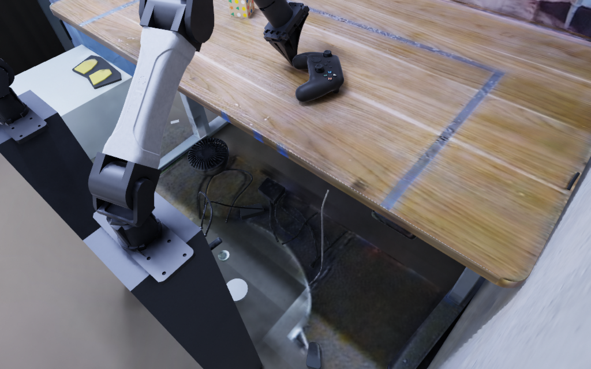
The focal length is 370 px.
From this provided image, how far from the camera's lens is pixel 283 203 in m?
1.731

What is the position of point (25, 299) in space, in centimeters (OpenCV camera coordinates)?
(-107.7, 45.9, 149.1)

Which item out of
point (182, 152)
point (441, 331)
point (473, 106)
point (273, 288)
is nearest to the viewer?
point (473, 106)

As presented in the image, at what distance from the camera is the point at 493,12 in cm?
102.4

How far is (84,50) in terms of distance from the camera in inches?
83.21

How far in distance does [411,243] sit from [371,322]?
0.384 metres

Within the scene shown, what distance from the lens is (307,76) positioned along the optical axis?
2.884ft

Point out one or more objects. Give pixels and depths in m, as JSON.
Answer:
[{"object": "floor fan", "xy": [212, 153], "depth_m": 1.835}, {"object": "black game controller", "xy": [322, 64], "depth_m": 0.829}]

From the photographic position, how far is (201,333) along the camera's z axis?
811 mm

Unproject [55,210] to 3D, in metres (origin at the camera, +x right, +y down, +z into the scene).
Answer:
(-0.614, 0.066, 0.959)

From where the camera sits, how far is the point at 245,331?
3.311 feet

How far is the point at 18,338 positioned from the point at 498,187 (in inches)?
65.81

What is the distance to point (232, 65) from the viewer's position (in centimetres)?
92.6

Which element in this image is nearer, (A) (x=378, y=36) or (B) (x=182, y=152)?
(A) (x=378, y=36)

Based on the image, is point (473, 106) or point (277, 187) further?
point (277, 187)

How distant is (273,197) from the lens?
171.8 cm

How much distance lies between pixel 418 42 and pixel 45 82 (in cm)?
188.4

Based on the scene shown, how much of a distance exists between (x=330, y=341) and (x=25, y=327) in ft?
3.771
